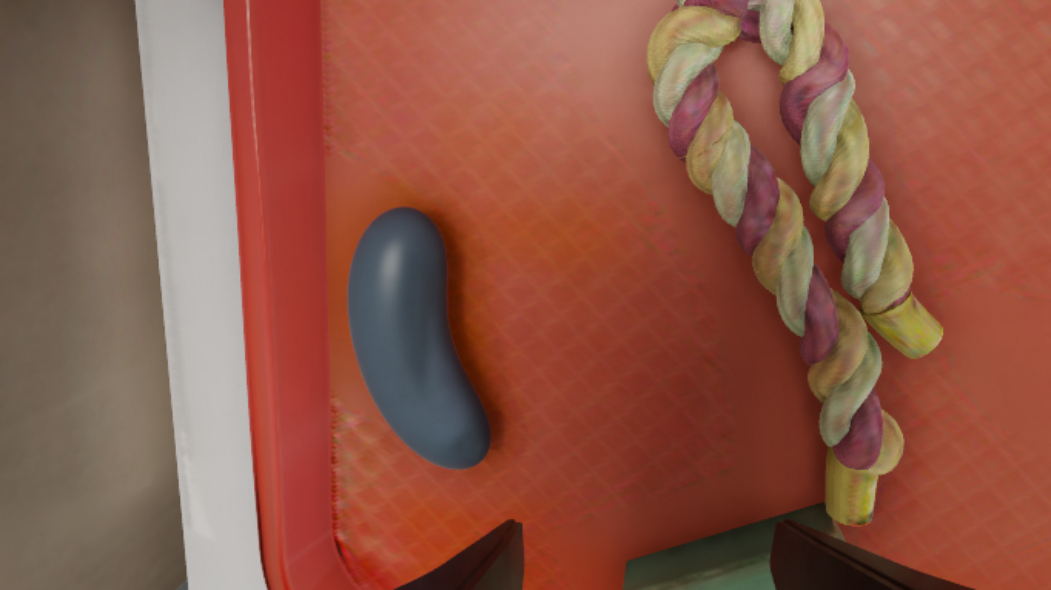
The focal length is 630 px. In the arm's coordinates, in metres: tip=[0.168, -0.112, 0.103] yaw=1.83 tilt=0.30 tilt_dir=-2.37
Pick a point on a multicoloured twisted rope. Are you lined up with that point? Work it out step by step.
Multicoloured twisted rope: pixel (869, 264)
Where the gripper would land: (662, 381)
Offset right in the picture ≈ 0.049 m
Offset up in the picture ≈ 0.039 m
Picture right, in the arm's axes = (cos(yaw), sin(yaw)) = (cos(1.83), sin(1.83)) = (-0.256, 0.967)
Picture up, in the arm's axes = (-sin(yaw), cos(yaw)) = (-0.967, -0.256)
Move = offset right × picture right + offset up × picture up = 0.049 × (-0.256, 0.967) + 0.039 × (-0.967, -0.256) = (-0.050, 0.037) m
New position = tip + move = (0.168, -0.112) + (-0.050, 0.037) = (0.118, -0.075) m
Distance to move = √((-0.050)² + 0.037²) = 0.062 m
Lined up (within 0.02 m)? 0.062 ≥ 0.02, so no
